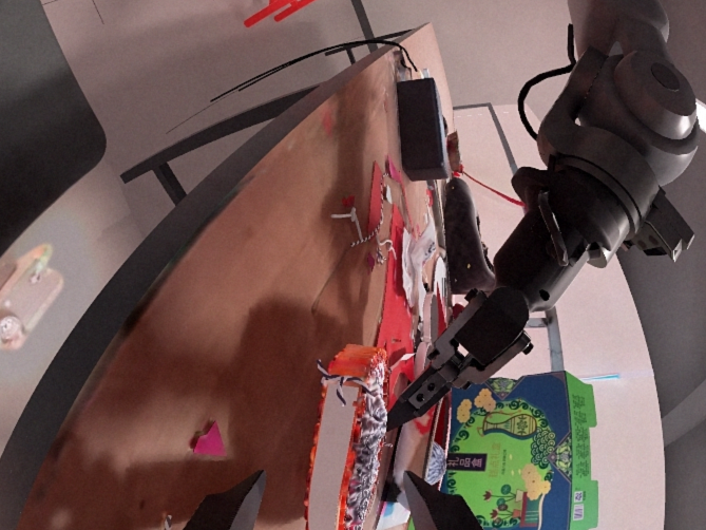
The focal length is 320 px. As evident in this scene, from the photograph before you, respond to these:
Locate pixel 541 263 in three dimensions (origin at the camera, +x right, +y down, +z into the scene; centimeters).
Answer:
(10.2, -0.1, 14.9)

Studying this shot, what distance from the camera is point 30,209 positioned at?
319 mm

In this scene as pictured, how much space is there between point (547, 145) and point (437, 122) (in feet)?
0.65

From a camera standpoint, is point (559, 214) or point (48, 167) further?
point (48, 167)

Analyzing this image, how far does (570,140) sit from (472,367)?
15.0 centimetres

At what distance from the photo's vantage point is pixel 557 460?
41.4cm

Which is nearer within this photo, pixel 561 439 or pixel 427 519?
pixel 427 519

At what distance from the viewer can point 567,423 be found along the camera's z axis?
0.45 m

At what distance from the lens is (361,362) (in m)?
0.12

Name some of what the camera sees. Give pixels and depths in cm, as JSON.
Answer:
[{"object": "pink triangle", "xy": [203, 445], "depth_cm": 8.6}, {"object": "crumpled white tissue", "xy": [412, 252], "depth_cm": 32.3}, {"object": "black power bank", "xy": [430, 145], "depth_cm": 34.3}, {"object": "rounded woven block", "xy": [340, 497], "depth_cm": 8.7}, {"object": "red paper strip", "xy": [375, 195], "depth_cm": 25.7}]

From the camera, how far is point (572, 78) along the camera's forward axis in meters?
0.15

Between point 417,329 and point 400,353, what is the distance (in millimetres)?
90

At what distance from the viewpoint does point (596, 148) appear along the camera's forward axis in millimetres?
134

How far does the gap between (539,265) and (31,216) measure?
660 mm

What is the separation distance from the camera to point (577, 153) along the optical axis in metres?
0.14

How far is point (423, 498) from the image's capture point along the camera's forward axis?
0.267 ft

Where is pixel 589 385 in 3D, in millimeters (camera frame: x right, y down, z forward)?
(491, 244, 492)

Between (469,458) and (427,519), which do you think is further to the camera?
(469,458)
